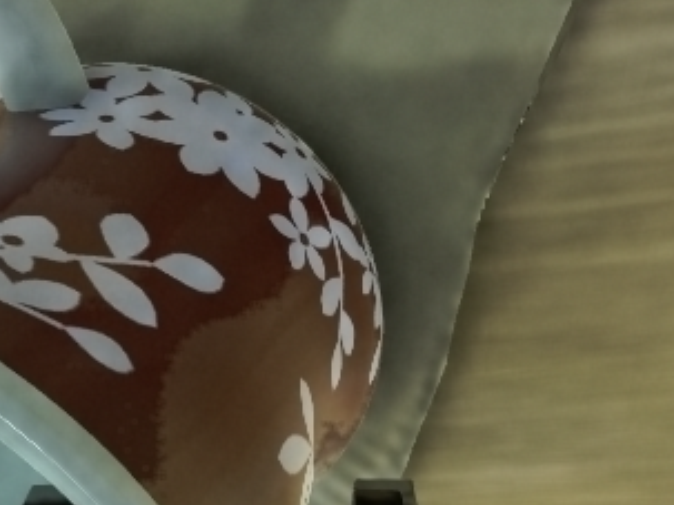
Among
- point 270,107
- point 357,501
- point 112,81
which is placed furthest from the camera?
point 270,107

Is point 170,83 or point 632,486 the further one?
point 632,486

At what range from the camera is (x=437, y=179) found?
0.142 m

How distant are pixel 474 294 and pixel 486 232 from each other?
0.51 inches

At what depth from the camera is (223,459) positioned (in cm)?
7.5

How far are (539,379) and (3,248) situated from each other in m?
0.114

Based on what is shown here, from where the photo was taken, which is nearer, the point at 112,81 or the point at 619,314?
the point at 112,81

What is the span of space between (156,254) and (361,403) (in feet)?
0.191

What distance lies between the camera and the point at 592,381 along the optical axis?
156 mm

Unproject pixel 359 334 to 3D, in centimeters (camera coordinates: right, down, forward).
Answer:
(0.3, 1.3, 12.6)

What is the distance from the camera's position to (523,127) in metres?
0.141

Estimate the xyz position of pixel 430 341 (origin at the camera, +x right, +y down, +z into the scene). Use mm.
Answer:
(18, 18, 153)

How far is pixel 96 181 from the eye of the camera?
0.309 ft

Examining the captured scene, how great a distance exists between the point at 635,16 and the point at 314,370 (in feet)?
0.258

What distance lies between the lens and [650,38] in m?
0.132

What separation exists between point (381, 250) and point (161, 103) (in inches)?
2.03

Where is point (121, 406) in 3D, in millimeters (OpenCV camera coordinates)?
(-18, 13, 64)

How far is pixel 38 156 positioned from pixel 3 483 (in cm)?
7.9

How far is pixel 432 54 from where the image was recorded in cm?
13.5

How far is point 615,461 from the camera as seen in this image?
0.530 feet

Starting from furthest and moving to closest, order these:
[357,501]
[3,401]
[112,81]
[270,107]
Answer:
[270,107] → [112,81] → [357,501] → [3,401]

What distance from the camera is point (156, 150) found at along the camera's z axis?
4.26 inches

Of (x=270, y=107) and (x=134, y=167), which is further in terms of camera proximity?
(x=270, y=107)
